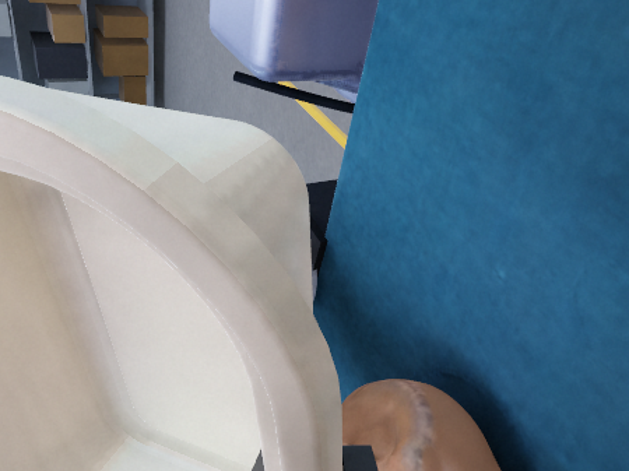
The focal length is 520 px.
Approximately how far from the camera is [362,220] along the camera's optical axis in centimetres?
54.8

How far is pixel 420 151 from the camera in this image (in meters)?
0.449

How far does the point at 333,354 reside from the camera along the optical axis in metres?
0.661

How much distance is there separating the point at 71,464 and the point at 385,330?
1.297 feet

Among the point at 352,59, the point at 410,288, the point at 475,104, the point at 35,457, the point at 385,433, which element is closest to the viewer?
the point at 35,457

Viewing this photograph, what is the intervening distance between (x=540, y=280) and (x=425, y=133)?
0.505 feet

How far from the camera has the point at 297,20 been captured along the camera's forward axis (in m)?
0.620

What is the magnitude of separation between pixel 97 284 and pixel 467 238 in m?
0.328

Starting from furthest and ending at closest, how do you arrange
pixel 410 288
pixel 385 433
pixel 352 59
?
pixel 352 59
pixel 410 288
pixel 385 433

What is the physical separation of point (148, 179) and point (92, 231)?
10.2 cm

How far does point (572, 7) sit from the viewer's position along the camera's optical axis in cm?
30.3

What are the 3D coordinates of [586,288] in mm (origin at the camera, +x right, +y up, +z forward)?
(177, -33, 334)

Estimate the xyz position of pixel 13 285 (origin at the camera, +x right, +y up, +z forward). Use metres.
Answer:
(-0.082, -0.013, 0.146)

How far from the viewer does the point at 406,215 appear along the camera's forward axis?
48.3cm

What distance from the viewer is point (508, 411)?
0.417m

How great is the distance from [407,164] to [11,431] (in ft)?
1.219

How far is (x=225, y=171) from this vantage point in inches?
2.81

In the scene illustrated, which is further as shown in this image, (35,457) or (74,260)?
(35,457)

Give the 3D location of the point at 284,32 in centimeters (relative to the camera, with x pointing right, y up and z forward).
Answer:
(-3.7, 25.2, 62.3)

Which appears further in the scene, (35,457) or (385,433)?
(385,433)

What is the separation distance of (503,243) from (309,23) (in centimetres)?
39.5

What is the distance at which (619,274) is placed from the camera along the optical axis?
0.313 meters

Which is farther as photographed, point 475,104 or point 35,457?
point 475,104
